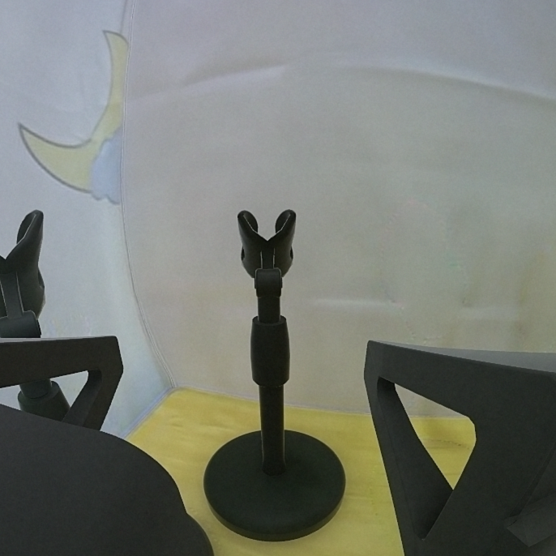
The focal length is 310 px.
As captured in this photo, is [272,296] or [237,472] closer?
[272,296]

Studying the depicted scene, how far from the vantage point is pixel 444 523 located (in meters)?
0.041

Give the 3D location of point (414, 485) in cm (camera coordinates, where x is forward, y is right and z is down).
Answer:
(6.0, 3.3, 5.1)

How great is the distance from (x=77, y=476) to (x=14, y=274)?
11.3cm

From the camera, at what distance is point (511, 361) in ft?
0.119

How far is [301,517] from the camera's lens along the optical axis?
0.533 feet

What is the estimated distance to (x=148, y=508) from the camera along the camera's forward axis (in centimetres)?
1.7

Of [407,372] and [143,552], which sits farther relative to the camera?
[407,372]

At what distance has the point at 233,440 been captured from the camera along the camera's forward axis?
240mm

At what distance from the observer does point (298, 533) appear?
0.159m

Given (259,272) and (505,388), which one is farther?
(259,272)

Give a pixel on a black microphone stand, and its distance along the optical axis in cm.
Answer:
(251, 487), 18.7 cm

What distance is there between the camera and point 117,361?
9.7cm

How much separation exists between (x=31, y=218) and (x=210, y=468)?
20.6 centimetres

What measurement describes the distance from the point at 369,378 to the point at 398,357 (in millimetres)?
26

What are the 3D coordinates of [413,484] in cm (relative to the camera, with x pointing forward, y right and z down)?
(6.1, 3.3, 5.1)

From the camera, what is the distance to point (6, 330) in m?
0.079

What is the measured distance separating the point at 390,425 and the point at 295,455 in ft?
0.573
